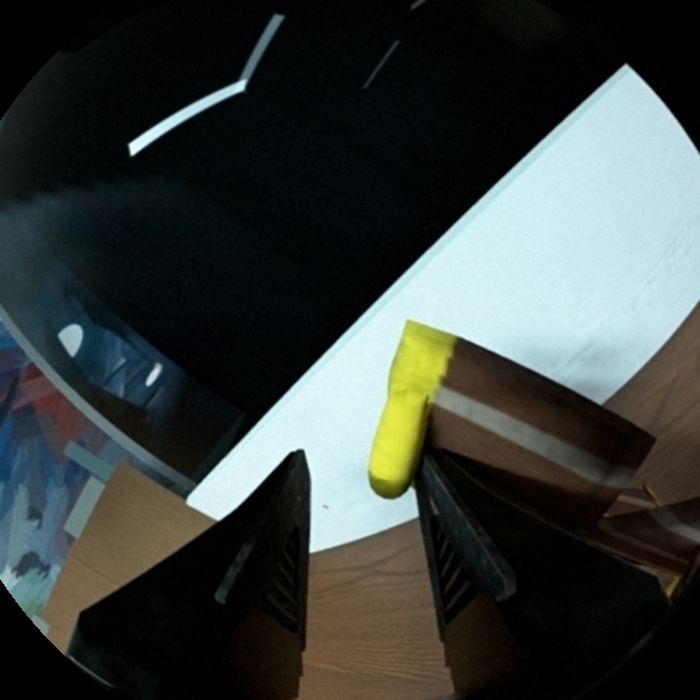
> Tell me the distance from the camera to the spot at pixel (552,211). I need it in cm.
21.7
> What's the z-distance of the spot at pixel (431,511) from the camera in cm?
6.5
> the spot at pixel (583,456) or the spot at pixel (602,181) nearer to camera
spot at pixel (583,456)
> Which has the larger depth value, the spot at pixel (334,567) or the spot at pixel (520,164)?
spot at pixel (334,567)
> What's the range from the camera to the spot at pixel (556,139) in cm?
17.7
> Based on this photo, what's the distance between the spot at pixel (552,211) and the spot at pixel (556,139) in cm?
7.8
